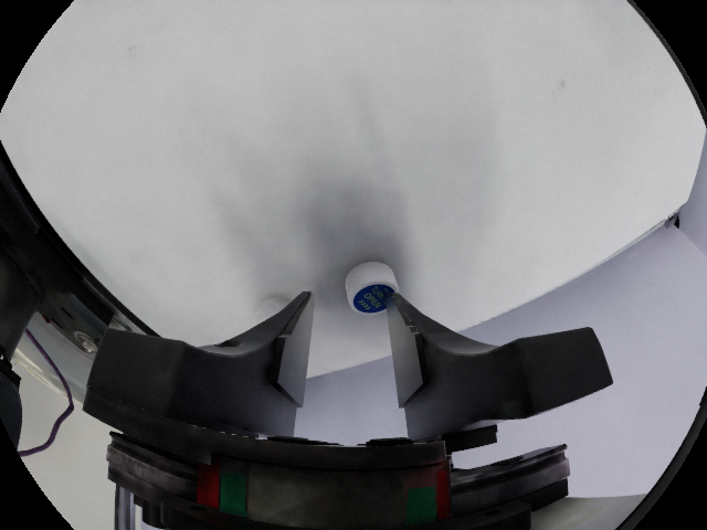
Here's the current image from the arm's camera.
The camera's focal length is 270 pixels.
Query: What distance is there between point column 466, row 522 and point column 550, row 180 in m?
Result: Approximately 0.177 metres
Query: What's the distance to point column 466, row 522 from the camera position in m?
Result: Approximately 0.020 metres
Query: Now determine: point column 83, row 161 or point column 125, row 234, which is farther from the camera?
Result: Point column 125, row 234
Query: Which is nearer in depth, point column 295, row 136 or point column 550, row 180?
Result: Point column 295, row 136
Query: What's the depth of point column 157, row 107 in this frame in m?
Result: Approximately 0.078 metres
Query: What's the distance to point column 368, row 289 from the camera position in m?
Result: Approximately 0.145 metres
